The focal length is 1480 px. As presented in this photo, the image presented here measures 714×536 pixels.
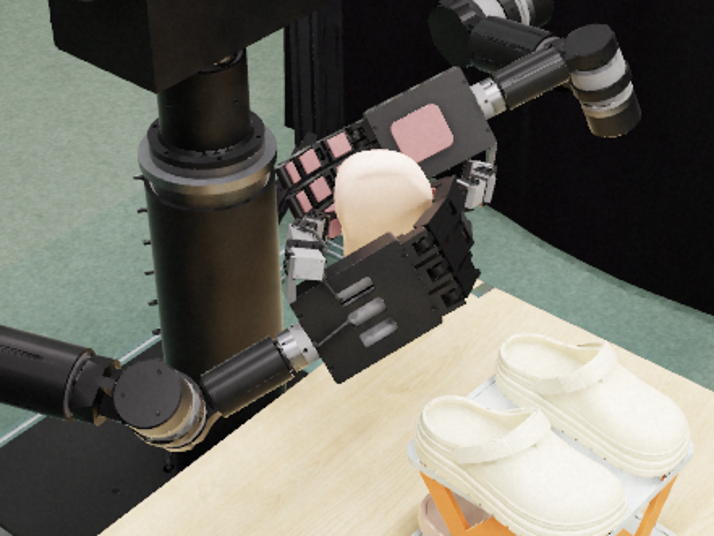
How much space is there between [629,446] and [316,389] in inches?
21.53

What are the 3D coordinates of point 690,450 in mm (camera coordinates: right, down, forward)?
(389, 214, 1716)

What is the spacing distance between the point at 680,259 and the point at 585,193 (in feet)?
0.851

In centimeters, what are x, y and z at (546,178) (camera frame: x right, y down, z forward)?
(42.4, -19.9, 328.9)

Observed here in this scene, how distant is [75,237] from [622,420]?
2.062 m

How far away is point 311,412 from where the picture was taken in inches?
80.30

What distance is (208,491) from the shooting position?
6.311ft

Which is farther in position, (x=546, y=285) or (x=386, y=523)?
(x=546, y=285)

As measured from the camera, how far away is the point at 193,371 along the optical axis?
2022mm

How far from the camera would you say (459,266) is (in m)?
1.584

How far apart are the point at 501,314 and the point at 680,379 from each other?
0.287 metres

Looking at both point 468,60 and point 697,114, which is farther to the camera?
point 697,114

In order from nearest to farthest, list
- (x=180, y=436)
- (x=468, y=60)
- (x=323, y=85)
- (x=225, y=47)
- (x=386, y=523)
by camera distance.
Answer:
(x=180, y=436) → (x=225, y=47) → (x=386, y=523) → (x=468, y=60) → (x=323, y=85)

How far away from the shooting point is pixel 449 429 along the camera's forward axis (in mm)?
1711

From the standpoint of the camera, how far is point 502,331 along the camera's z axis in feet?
7.124

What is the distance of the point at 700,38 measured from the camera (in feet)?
9.383

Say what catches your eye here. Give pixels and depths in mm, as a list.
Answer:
- cream clog (541, 470): 1602 mm

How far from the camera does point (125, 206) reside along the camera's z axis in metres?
3.582
